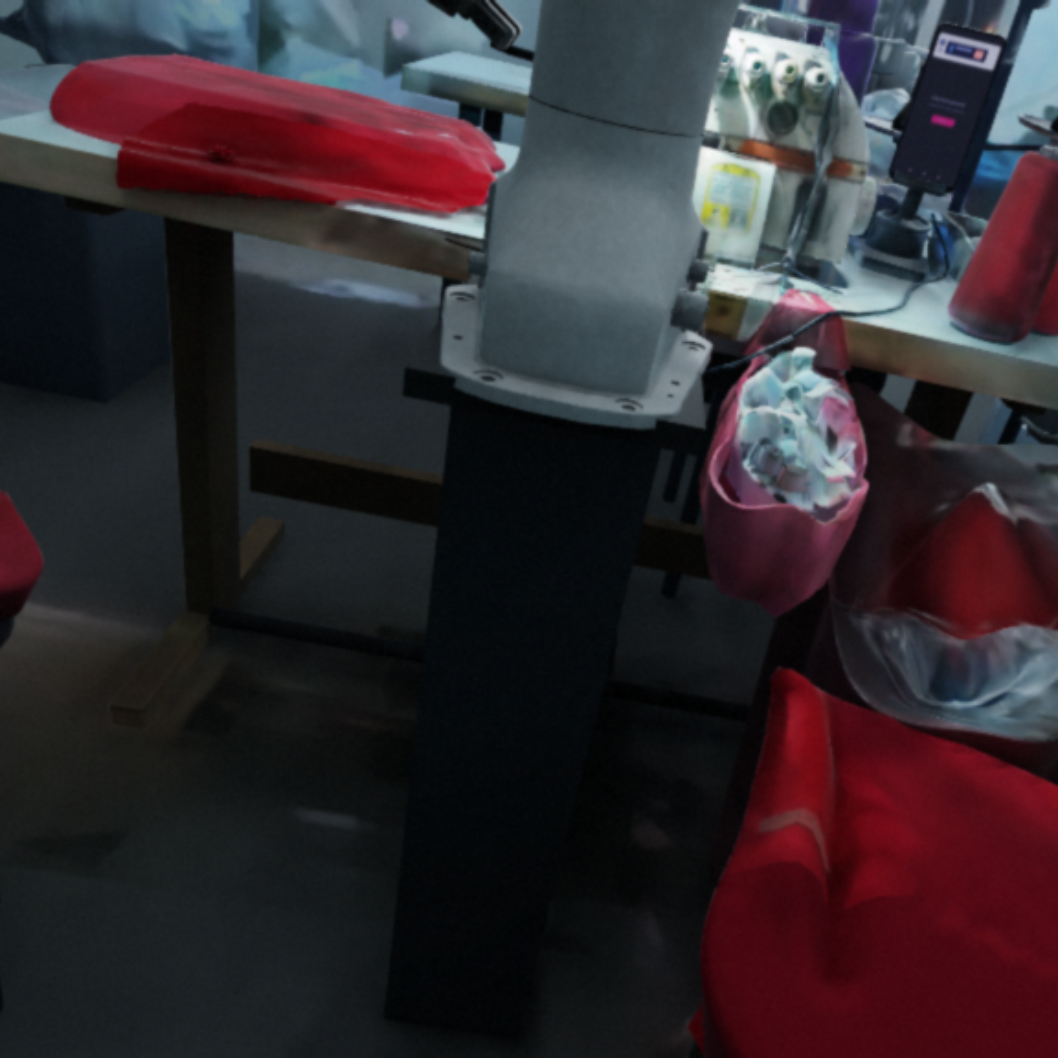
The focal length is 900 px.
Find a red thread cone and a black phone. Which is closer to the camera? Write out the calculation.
Red thread cone: pixel (1051, 193), depth ≈ 79.5 cm
Black phone: pixel (954, 50), depth ≈ 99.8 cm
Depths: 79.5 < 99.8
Closer: red thread cone
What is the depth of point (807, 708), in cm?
68.0
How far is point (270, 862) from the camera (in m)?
1.061
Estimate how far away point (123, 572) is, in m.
1.448
